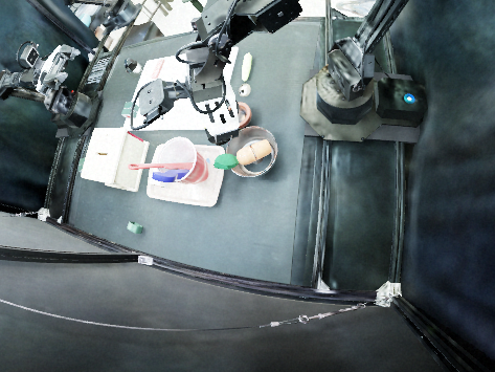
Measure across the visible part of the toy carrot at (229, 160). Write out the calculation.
True span ≈ 8.8 cm
Edges: (214, 165), (253, 153)
Apparent span = √((253 − 214)² + (165 − 153)²) = 41 px
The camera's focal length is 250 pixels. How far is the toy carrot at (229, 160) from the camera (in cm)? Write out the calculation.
Depth = focal length × true span ÷ apparent span = 250 × 8.8 ÷ 41 = 53.7 cm
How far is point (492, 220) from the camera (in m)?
0.166
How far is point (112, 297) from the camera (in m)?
0.281
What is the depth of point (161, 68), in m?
0.752
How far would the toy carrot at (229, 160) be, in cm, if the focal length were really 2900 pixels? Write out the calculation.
Depth = focal length × true span ÷ apparent span = 2900 × 8.8 ÷ 41 = 622.4 cm
